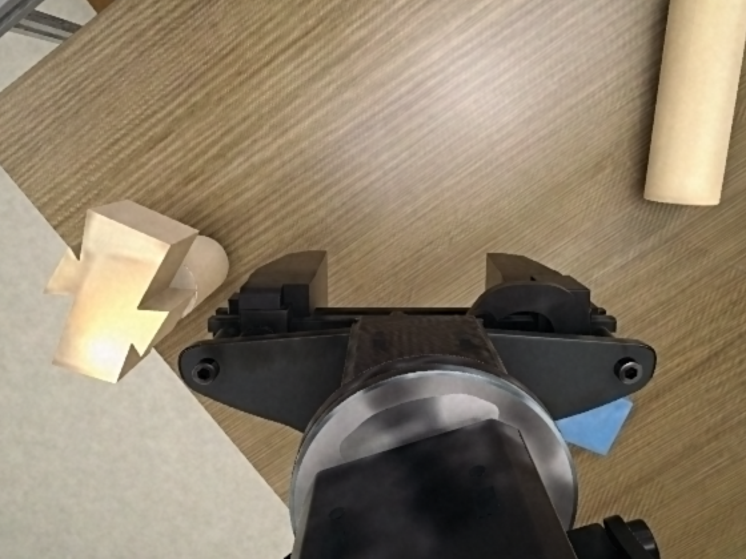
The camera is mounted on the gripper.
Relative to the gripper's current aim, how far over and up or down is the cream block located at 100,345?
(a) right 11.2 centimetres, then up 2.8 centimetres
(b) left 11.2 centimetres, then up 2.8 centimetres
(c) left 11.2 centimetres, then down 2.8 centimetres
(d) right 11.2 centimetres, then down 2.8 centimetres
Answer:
c
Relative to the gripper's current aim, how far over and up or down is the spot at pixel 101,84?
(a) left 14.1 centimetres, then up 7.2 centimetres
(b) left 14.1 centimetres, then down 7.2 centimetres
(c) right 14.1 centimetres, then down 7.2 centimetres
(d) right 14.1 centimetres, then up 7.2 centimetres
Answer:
a
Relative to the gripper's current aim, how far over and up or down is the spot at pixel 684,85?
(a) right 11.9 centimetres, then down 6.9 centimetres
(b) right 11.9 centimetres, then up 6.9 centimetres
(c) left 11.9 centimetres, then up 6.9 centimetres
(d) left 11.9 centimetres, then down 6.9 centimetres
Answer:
b
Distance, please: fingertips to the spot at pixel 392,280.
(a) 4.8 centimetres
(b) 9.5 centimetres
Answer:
b
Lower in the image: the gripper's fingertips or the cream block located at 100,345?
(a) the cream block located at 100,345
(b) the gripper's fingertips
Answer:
a
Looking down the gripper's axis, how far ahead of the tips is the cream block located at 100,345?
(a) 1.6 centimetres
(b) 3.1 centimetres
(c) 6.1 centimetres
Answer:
a
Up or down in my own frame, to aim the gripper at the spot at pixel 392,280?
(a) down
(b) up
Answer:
a
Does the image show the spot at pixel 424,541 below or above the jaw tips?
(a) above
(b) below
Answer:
b
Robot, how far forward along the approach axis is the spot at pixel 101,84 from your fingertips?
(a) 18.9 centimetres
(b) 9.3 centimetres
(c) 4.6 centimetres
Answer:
b
